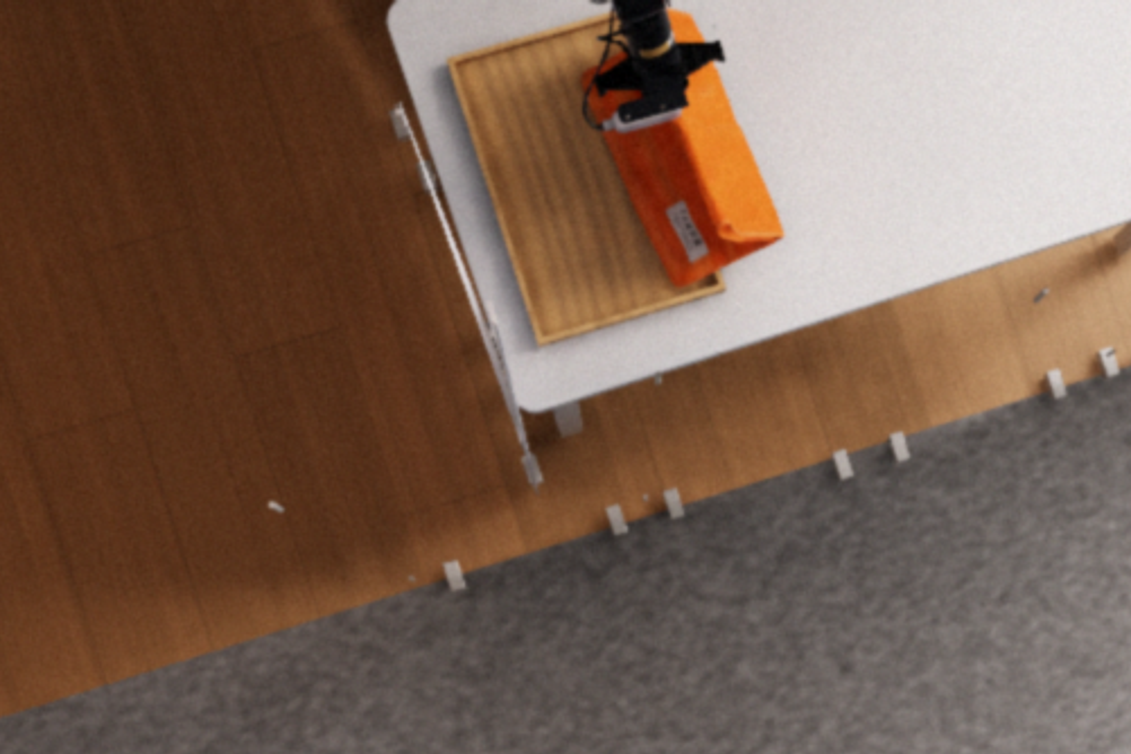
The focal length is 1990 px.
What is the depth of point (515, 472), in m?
3.479
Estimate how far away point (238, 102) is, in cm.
344.3
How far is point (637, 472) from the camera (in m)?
3.501
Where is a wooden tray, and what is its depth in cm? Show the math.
Position in the image: (565, 240)
Edge pixels: (542, 40), (629, 311)
Size in pixels = sqrt((629 - 542)^2 + (311 - 40)^2) = 285 px
True size ≈ 39.2 cm
Distance from the camera = focal length * true size / size in pixels = 1990 * 39.2 / 285 = 273.7 cm
